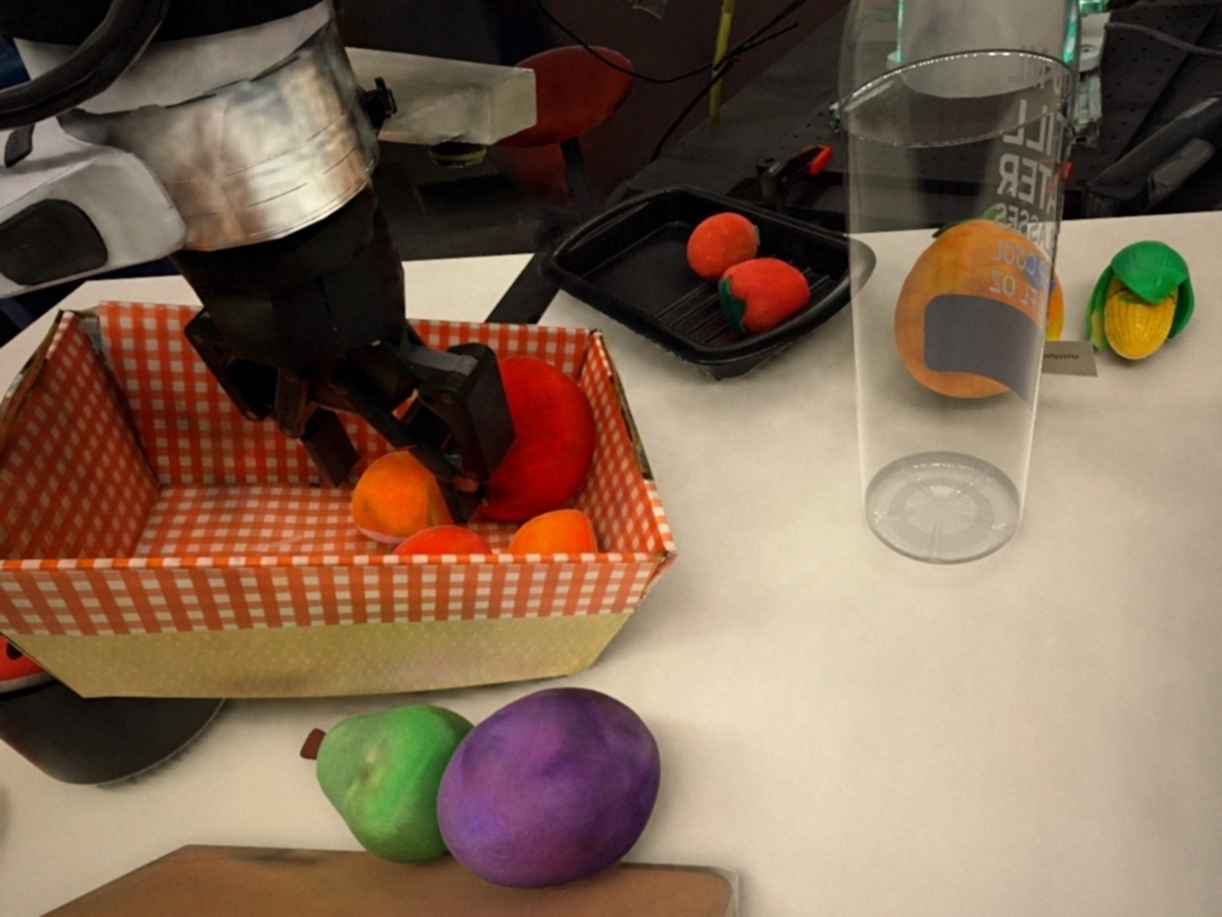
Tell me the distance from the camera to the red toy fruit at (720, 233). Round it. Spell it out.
fifty-six centimetres

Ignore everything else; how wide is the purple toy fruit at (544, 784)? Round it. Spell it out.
eight centimetres

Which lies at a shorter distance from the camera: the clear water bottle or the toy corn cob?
the clear water bottle

